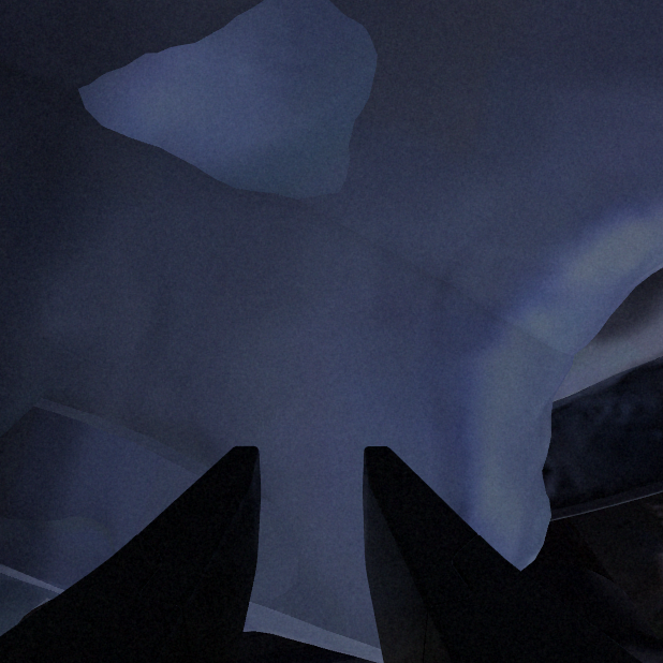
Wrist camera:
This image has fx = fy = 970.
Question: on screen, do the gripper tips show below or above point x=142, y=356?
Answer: The gripper tips appear below point x=142, y=356 in the picture.

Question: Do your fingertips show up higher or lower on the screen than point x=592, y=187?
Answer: In the photo, the fingertips appear lower than point x=592, y=187.

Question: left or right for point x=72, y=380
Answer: left

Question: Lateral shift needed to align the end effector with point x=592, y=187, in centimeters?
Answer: About 6.1 centimeters to the right, I think.

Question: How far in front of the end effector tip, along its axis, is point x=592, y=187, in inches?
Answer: Point x=592, y=187: 3.1 inches.

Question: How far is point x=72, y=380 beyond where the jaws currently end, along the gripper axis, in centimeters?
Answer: 5.2 centimeters in the pointing direction.

